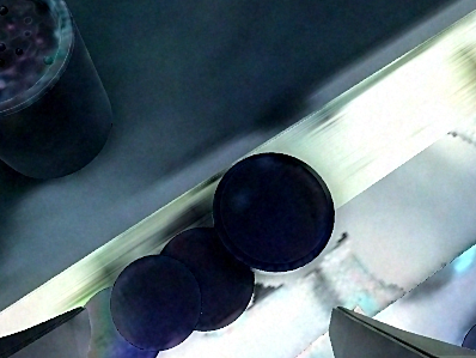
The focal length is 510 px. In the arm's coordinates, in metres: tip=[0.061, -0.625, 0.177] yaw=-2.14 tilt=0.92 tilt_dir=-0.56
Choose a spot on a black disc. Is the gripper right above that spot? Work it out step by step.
Black disc: at (223, 298)
Going straight down, the gripper lands at: (209, 321)
Offset right in the image ≈ 0.006 m
Offset up in the image ≈ 0.011 m
Image right, in the arm's axes = (cos(yaw), sin(yaw)) = (cos(-2.14), sin(-2.14)) = (-0.539, -0.842)
Image up, in the arm's axes = (-sin(yaw), cos(yaw)) = (0.842, -0.539)
Move = offset right × image right + offset up × image up = 0.006 × (-0.539, -0.842) + 0.011 × (0.842, -0.539) = (0.006, -0.011) m
New position = tip + move = (0.061, -0.625) + (0.006, -0.011) = (0.067, -0.636) m
Distance to move = √(0.006² + (-0.011)²) = 0.013 m
Lined up (within 0.02 m)? 0.013 < 0.02, so yes
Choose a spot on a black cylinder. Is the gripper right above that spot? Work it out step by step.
Black cylinder: at (23, 84)
Going straight down, the gripper lands at: (209, 321)
Offset right in the image ≈ -0.077 m
Offset up in the image ≈ 0.094 m
Image right, in the arm's axes = (cos(yaw), sin(yaw)) = (cos(-2.14), sin(-2.14)) = (-0.539, -0.842)
Image up, in the arm's axes = (-sin(yaw), cos(yaw)) = (0.842, -0.539)
Move = offset right × image right + offset up × image up = -0.077 × (-0.539, -0.842) + 0.094 × (0.842, -0.539) = (0.121, 0.014) m
New position = tip + move = (0.061, -0.625) + (0.121, 0.014) = (0.182, -0.611) m
Distance to move = √(0.121² + 0.014²) = 0.122 m
Lined up (within 0.02 m)? 0.122 ≥ 0.02, so no
